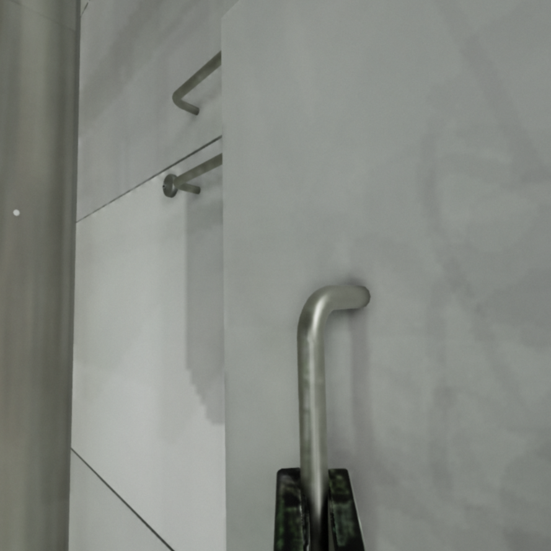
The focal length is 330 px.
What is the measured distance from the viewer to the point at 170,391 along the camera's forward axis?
0.35 m

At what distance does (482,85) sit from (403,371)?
0.271 feet

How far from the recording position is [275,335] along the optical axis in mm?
138

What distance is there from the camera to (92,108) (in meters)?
0.58

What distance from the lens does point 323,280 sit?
121 millimetres

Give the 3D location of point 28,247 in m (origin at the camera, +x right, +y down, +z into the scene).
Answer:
(-0.475, -0.054, 0.665)

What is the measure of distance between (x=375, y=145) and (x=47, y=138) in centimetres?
80.6

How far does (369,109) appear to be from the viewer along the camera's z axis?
110mm

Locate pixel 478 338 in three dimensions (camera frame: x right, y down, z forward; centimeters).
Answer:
(5.3, 1.7, 8.4)

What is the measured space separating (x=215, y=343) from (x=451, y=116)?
25.6cm

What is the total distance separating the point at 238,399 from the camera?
0.506ft

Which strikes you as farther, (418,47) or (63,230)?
(63,230)

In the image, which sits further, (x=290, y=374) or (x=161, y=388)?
(x=161, y=388)

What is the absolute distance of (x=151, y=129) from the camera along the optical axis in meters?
0.41

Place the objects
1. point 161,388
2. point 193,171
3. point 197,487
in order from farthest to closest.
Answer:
point 161,388
point 197,487
point 193,171

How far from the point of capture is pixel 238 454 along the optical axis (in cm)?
15.3

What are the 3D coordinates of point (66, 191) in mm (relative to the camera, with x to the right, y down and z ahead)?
(-435, -176, 716)

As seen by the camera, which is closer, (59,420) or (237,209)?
(237,209)

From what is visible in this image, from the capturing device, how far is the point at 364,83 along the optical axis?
11.2 centimetres

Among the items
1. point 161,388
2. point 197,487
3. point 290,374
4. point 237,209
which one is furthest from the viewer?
point 161,388

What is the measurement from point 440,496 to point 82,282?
62.2cm

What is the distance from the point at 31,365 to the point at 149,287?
43.5cm

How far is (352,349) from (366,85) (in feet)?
0.29
